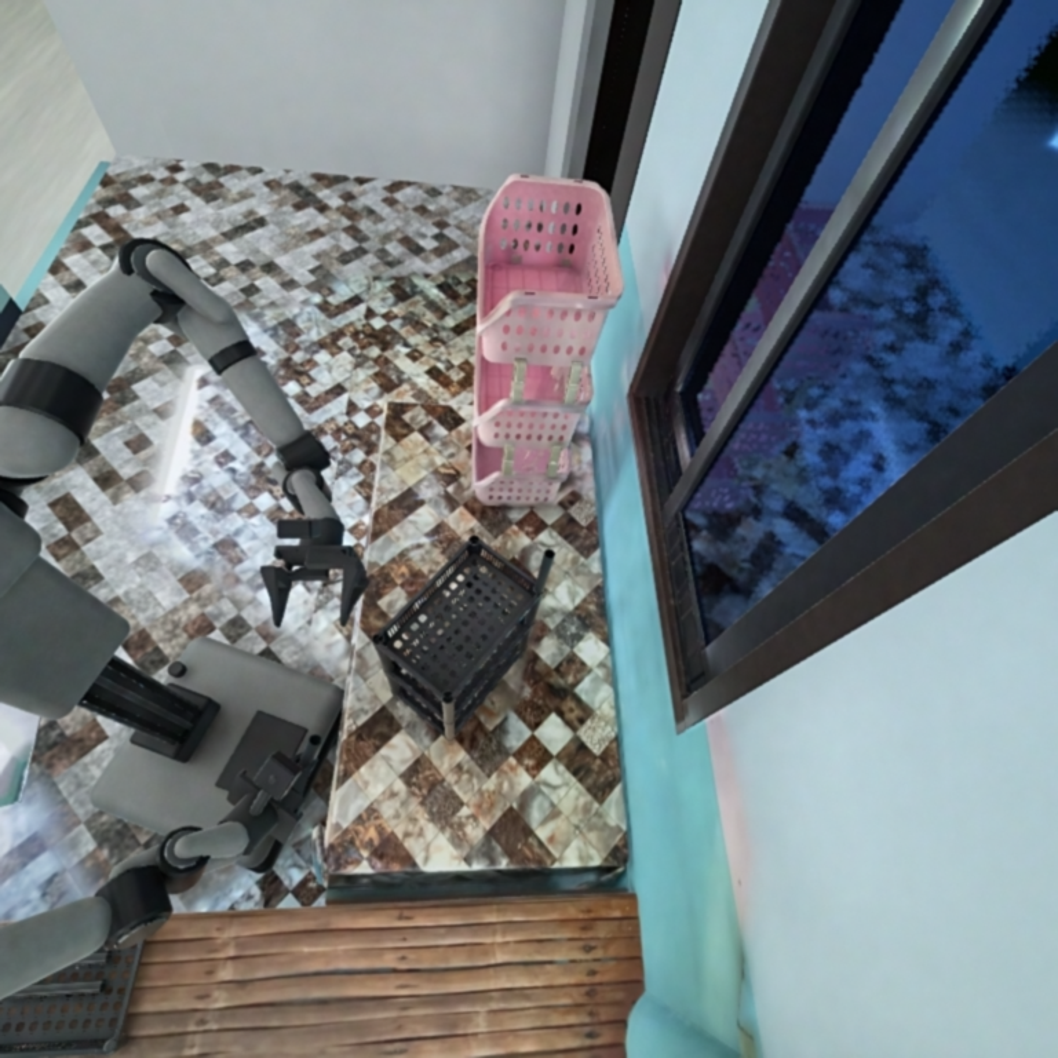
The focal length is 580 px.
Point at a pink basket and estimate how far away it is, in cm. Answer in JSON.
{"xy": [542, 323], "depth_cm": 99.0}
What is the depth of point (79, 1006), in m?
0.94
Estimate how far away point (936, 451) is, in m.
0.45
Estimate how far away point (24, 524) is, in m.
0.67
